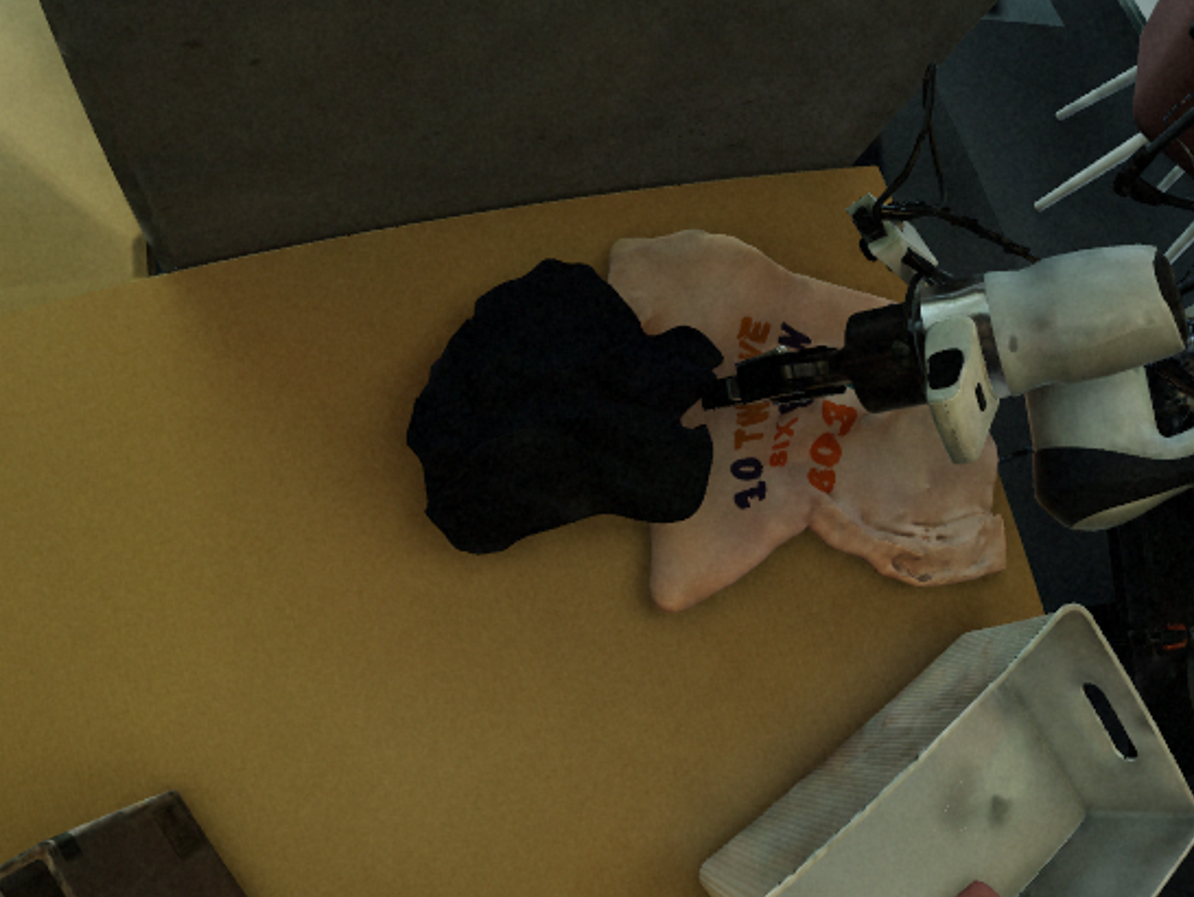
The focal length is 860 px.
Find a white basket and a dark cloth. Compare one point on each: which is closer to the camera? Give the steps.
White basket: pixel (985, 784), depth: about 75.5 cm
Dark cloth: pixel (510, 445), depth: about 60.0 cm
Compare the depths: 60.0 < 75.5
Answer: dark cloth
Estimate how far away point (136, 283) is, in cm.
65.5
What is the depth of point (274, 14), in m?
0.449
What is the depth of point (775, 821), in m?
0.656
